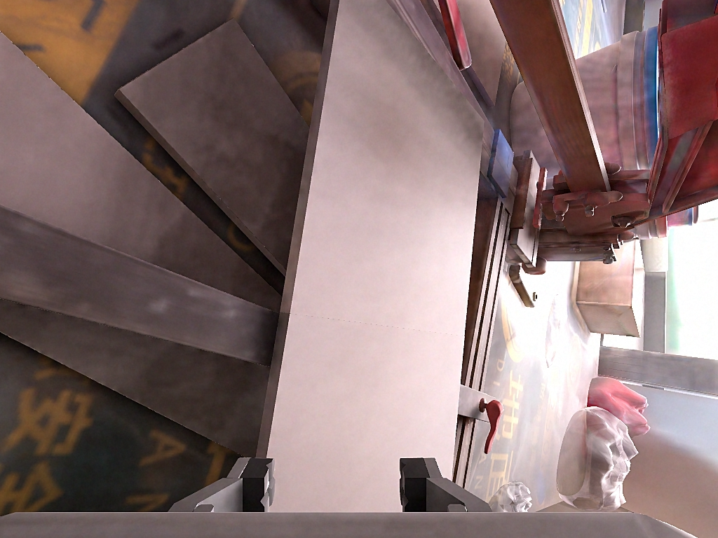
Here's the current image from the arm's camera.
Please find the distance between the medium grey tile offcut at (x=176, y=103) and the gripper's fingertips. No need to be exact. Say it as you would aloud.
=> twenty-two centimetres
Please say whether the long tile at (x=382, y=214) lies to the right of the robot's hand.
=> yep
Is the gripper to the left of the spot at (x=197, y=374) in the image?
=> nope
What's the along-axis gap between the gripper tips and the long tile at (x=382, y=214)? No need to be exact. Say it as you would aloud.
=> twelve centimetres
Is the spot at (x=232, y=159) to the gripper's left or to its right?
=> left
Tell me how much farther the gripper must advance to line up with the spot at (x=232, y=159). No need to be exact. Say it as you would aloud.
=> nine centimetres
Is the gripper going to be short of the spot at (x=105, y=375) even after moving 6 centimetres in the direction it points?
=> nope
